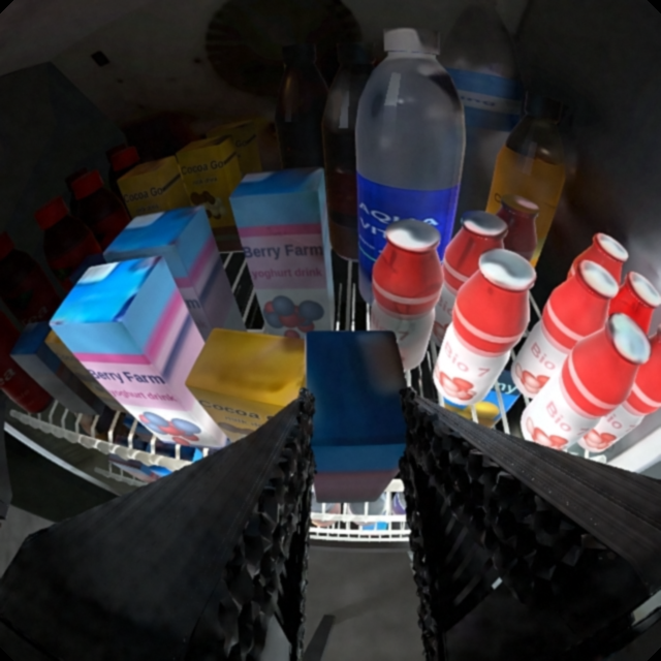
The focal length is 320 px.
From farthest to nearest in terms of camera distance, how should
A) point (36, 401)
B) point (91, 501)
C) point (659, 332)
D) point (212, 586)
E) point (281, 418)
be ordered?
point (91, 501), point (36, 401), point (659, 332), point (281, 418), point (212, 586)

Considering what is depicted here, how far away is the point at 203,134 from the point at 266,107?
0.09 m

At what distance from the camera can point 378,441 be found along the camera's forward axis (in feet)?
0.24

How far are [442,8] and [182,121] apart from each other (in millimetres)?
329

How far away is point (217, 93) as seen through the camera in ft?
0.92

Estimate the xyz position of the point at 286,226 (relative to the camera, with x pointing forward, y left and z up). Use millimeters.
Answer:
(158, 23, 54)

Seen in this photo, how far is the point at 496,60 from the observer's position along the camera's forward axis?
15.8cm

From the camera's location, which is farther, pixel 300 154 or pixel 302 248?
pixel 300 154

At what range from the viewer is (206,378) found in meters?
0.12

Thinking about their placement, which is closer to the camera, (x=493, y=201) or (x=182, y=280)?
(x=182, y=280)

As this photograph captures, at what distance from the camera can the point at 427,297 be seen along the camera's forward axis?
0.515 ft

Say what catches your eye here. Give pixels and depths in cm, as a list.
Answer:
- small blue topped carton (362, 409): 8.1 cm

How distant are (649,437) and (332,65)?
419mm

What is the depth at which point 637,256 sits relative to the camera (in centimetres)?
13.4

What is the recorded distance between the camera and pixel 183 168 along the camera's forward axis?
248 millimetres

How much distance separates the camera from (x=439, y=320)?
0.668 ft

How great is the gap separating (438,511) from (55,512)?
1.674ft

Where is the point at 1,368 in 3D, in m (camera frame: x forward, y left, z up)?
(0.148, 0.256, -0.029)
